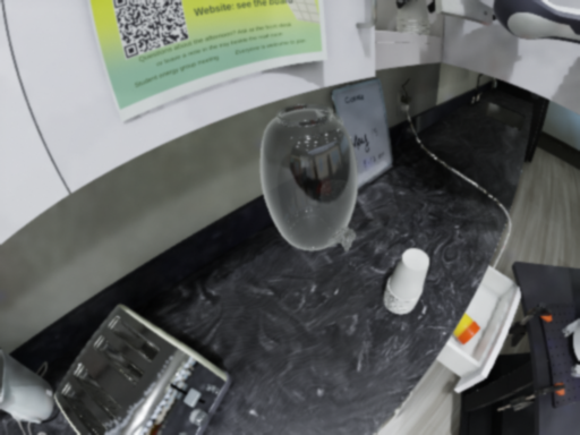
Prompt: How wide is the clear container? Reply in plain English.
Response: The width across the clear container works out to 218 millimeters.

Prompt: What size is the clear container along its longest edge? Reply in plain English.
Response: The object referred to as the clear container is roughly 362 millimeters long.

